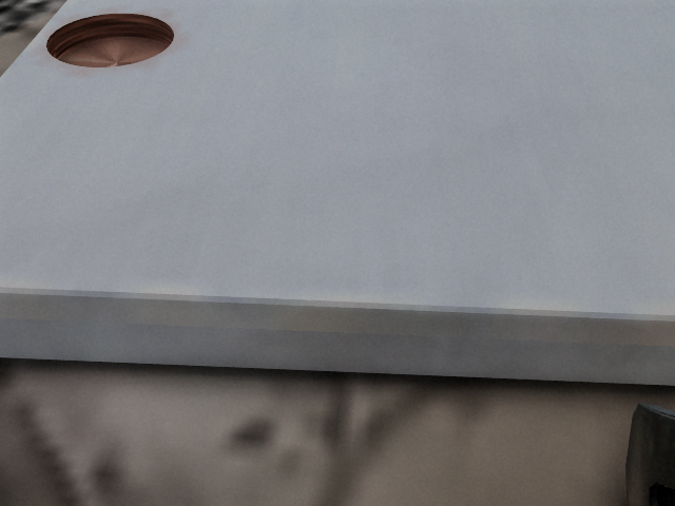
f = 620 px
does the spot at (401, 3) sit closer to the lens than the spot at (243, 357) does no
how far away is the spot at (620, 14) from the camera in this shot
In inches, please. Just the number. 7.2
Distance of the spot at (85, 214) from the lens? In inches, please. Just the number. 4.3
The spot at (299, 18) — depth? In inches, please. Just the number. 6.8
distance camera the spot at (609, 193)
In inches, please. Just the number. 4.7
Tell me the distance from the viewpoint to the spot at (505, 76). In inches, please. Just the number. 6.0
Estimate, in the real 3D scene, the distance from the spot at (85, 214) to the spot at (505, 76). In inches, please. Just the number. 4.1
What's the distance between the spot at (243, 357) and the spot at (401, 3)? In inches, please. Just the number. 4.9
